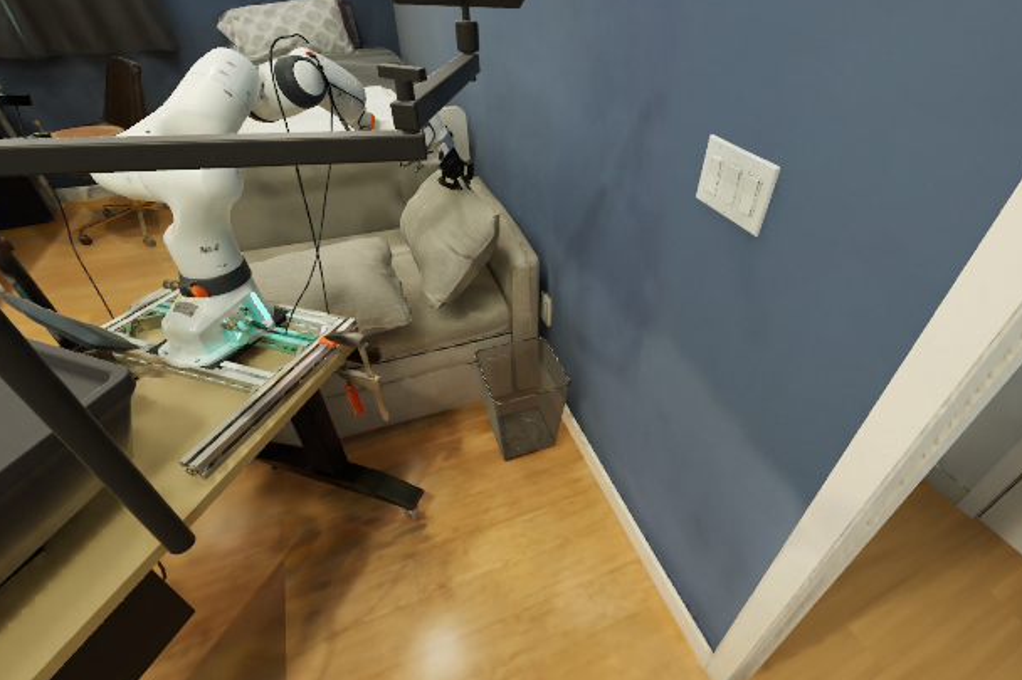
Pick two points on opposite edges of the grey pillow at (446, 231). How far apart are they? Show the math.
Real size ≈ 31.0 cm
Edges: (417, 265), (479, 196)
Apparent size = √((479 - 417)² + (265 - 196)²) = 93 px
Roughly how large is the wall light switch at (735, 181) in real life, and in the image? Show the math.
Real size ≈ 11.2 cm
Edges: (720, 213), (749, 153)
Apparent size = √((749 - 720)² + (213 - 153)²) = 67 px
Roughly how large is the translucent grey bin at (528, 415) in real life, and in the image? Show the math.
Real size ≈ 40.9 cm
Edges: (516, 340), (541, 449)
Apparent size = √((541 - 516)² + (449 - 340)²) = 112 px
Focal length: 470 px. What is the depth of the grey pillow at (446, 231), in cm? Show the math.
Depth = focal length × real size / apparent size = 470 × 31.0 / 93 = 156.7 cm
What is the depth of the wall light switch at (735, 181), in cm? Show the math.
Depth = focal length × real size / apparent size = 470 × 11.2 / 67 = 78.6 cm
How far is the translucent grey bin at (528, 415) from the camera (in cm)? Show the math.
Depth = focal length × real size / apparent size = 470 × 40.9 / 112 = 171.6 cm
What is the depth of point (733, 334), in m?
0.884
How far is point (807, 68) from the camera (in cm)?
62.9
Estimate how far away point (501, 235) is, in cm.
174.7
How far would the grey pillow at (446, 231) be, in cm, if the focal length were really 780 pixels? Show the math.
Depth = focal length × real size / apparent size = 780 × 31.0 / 93 = 260.0 cm
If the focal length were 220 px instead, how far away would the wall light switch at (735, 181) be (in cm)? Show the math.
Depth = focal length × real size / apparent size = 220 × 11.2 / 67 = 36.8 cm
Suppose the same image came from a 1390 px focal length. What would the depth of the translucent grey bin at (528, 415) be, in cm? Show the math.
Depth = focal length × real size / apparent size = 1390 × 40.9 / 112 = 507.6 cm
